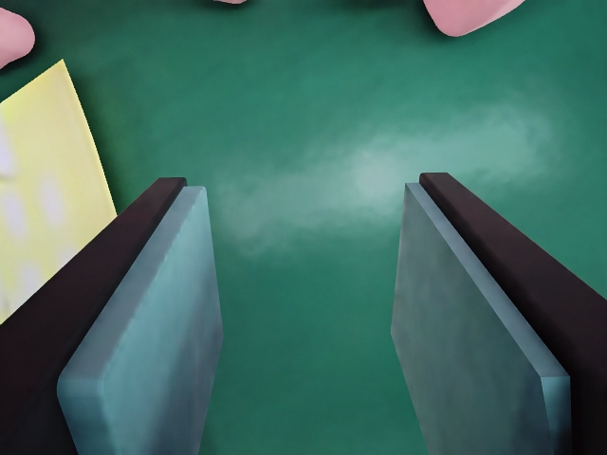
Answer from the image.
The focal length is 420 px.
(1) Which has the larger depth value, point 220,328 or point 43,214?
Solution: Point 43,214
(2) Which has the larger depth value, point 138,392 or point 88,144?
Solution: Point 88,144
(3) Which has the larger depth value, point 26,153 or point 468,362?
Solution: Point 26,153
